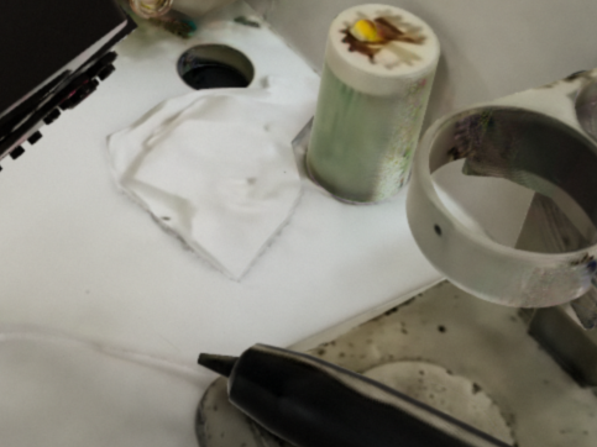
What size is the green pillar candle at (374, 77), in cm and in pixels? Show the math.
Physical size ≈ 12.5 cm
Edges: (344, 199), (393, 6)
Apparent size = √((393 - 344)² + (199 - 6)²) = 199 px
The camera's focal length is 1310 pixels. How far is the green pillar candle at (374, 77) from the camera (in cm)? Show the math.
Distance = focal length × physical size / apparent size = 1310 × 12.5 / 199 = 82.3 cm
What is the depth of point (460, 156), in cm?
59.6
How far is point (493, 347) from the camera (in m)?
0.728
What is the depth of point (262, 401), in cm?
64.6
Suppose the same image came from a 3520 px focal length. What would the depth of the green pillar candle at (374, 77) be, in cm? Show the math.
Distance = focal length × physical size / apparent size = 3520 × 12.5 / 199 = 221.1 cm
